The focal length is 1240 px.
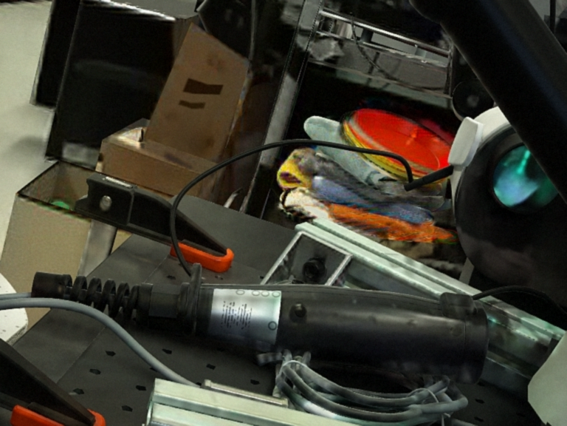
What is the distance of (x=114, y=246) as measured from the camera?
2058 mm

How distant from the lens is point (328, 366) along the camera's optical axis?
2.315 feet

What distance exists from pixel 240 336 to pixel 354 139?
3.316 ft

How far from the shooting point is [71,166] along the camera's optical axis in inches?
89.84

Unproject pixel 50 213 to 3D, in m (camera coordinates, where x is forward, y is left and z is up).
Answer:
(2.060, 0.388, -0.001)

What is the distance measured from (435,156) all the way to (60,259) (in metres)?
0.70

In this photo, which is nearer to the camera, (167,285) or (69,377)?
(69,377)

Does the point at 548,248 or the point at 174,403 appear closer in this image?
the point at 174,403

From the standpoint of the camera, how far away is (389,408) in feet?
2.05

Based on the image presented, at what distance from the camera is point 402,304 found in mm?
688

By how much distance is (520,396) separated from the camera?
75.1cm

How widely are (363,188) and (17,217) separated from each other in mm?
679

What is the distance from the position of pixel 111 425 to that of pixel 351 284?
26.4 centimetres

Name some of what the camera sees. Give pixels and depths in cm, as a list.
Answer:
- plate (368, 160): 162.1 cm
- black cylinder (352, 329): 67.5 cm

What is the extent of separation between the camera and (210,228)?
0.92 m

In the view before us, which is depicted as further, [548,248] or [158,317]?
[548,248]

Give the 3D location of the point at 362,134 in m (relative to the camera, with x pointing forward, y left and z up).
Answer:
(1.689, -0.108, 0.106)

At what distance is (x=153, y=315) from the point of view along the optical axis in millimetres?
680
